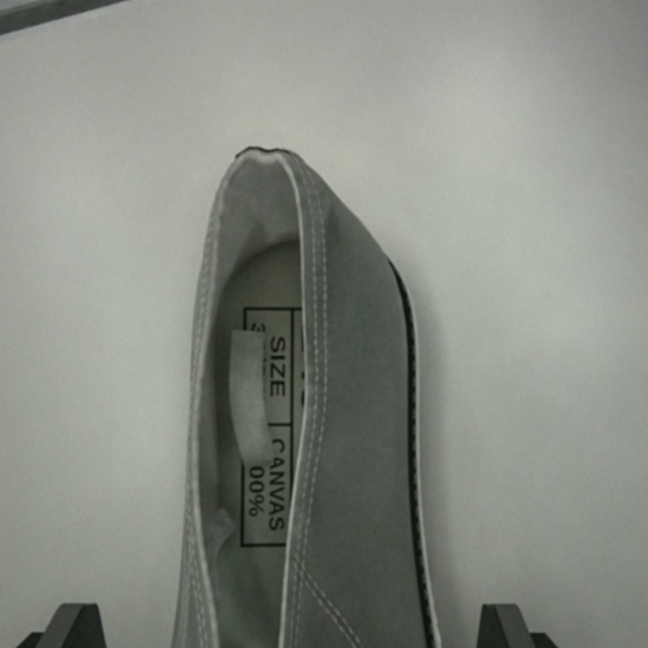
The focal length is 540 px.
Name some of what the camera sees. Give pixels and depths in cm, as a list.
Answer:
- grey shoe [297,387]: 15.8 cm

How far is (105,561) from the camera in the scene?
17.1 cm

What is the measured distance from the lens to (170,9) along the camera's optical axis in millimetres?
194

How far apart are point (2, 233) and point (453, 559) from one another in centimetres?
18.4

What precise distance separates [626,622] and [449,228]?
0.137 metres

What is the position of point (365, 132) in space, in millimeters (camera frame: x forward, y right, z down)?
(188, 14, -67)

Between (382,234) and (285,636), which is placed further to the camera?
(382,234)

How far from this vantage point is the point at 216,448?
153 millimetres

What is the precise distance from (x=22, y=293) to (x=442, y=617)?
17.2 centimetres

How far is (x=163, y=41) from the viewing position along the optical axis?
0.193m

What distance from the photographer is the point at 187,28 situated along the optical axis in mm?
193

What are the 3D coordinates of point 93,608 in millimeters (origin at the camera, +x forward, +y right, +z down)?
(118, -50, 62)

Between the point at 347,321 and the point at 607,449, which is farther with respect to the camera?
the point at 607,449

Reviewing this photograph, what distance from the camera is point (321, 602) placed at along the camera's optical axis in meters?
0.112

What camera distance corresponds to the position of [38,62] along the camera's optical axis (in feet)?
0.630

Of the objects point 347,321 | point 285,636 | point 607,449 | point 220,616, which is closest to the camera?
point 285,636

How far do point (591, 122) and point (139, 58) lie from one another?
161 mm

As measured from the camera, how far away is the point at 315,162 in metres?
0.187
